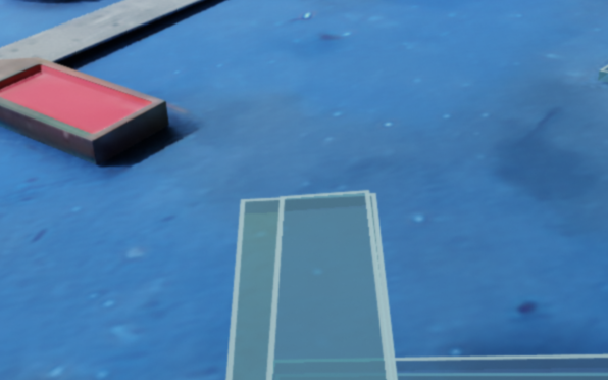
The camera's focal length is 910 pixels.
Report the depth value at pixel <302, 179>. (in meters) Answer in a sentence.
Answer: Pixel <302, 179> appears at a camera distance of 0.363 metres.
Report the depth value at pixel <190, 30>. (in meters) Answer in a sentence.
Answer: Pixel <190, 30> appears at a camera distance of 0.503 metres.
Report the depth value at pixel <95, 276>. (in meters) Answer in a sentence.
Answer: Pixel <95, 276> appears at a camera distance of 0.314 metres.
Report the depth value at pixel <332, 139>. (in meters) Answer in a sentence.
Answer: Pixel <332, 139> appears at a camera distance of 0.390 metres.
